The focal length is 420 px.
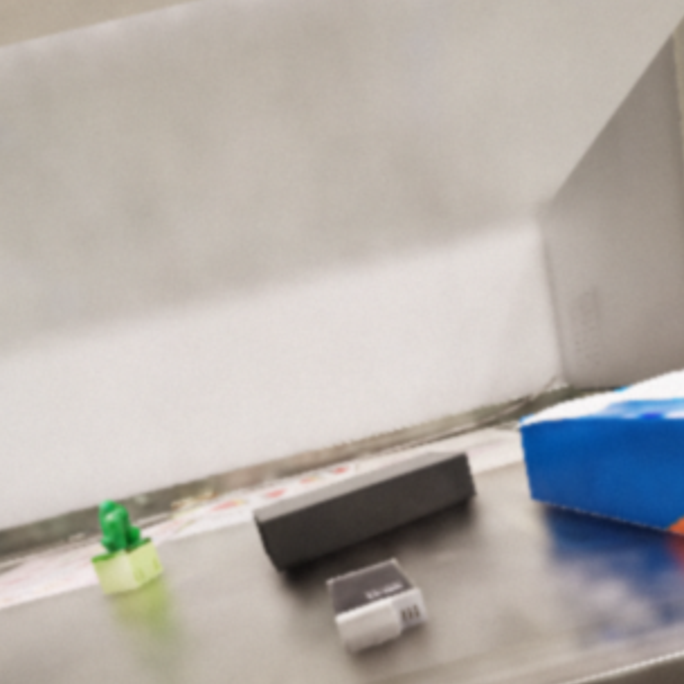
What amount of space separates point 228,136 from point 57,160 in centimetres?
24.1

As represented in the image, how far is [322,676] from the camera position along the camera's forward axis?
0.378 feet

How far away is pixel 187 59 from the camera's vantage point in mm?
783

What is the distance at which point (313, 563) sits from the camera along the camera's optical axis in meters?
0.23

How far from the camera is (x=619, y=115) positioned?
47.1 cm

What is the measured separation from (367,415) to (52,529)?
1.692 feet

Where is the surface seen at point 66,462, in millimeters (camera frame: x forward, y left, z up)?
(698, 426, -214)

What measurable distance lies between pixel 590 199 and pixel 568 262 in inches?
3.88

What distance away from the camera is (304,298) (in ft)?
2.37

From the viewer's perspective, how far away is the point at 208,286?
2.400ft

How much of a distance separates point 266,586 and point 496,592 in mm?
135

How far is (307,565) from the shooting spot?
231 millimetres

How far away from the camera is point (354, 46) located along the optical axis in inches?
30.51

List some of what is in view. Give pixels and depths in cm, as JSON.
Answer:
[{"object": "green toy cactus", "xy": [140, 556], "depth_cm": 29.2}, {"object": "black glasses case", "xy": [444, 478], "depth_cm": 28.0}, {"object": "blue tissue pack", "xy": [633, 464], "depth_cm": 16.4}]

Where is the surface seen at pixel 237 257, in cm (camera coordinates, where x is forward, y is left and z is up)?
(73.6, 14.2, 9.0)
